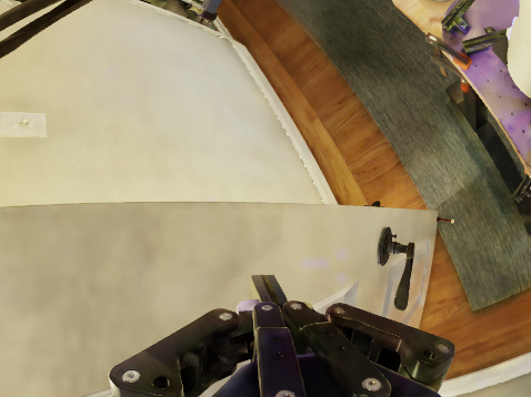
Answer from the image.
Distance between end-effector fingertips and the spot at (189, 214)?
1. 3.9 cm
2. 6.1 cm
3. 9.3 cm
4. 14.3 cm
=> 2.
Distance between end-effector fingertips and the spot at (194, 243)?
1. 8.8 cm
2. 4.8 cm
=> 2.
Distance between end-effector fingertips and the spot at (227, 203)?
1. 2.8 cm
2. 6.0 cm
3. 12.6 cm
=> 2.
